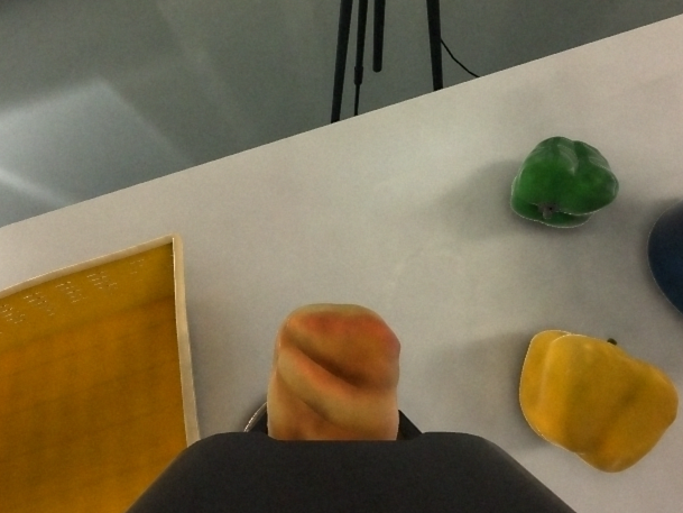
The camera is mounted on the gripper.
Which one is closer to the lens, the yellow bell pepper at pixel (x=606, y=393) or point (x=316, y=426), in this image?
A. the yellow bell pepper at pixel (x=606, y=393)
B. point (x=316, y=426)
B
Is distance camera to the green bell pepper at pixel (x=557, y=183) smaller than 15cm?
A. No
B. Yes
A
Which is nearer to us in this shot, point (x=122, y=377) or point (x=664, y=55)?
A. point (x=122, y=377)
B. point (x=664, y=55)
A
Out of point (x=559, y=85) and point (x=377, y=249), which one is the farther away?
A. point (x=559, y=85)
B. point (x=377, y=249)
A
Tell me the distance from the camera to point (x=166, y=323).
A. 20cm
B. 29cm
C. 43cm
D. 63cm
B
camera to point (x=491, y=234) distance pls
A. 48cm
B. 19cm
C. 30cm
D. 76cm
C
Can you estimate how far the green bell pepper at pixel (x=557, y=183) is from the yellow bell pepper at pixel (x=606, y=393)?
A. 34cm
B. 17cm
B
Please estimate how far point (x=166, y=323) lies from point (x=664, y=55).
A. 69cm
B. 49cm
A
